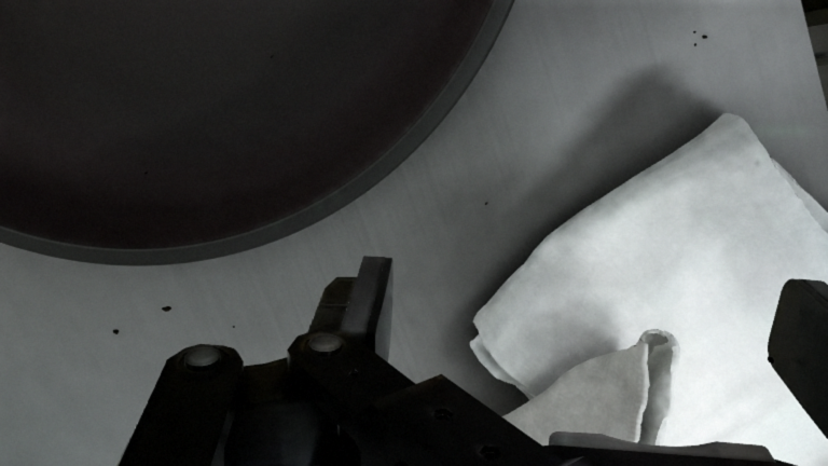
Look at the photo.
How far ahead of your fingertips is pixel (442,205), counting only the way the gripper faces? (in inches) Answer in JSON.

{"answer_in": 5.9}

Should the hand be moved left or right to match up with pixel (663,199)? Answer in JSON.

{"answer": "right"}

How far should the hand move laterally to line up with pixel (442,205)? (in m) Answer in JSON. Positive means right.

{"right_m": -0.033}

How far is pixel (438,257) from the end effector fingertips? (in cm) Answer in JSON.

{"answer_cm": 16.0}

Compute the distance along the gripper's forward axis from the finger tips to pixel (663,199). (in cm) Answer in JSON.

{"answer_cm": 12.2}

